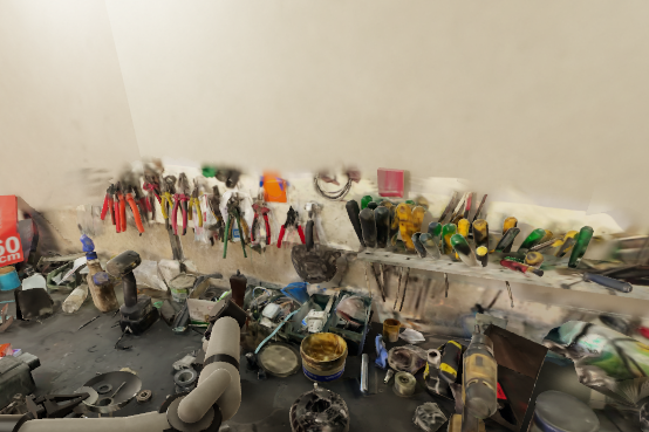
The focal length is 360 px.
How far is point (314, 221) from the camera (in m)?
1.024
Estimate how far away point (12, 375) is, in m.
0.827
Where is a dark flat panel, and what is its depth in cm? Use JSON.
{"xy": [513, 372], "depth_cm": 73.3}
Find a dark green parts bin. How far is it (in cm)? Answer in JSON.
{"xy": [355, 331], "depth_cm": 101.5}
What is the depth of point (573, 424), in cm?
63.9
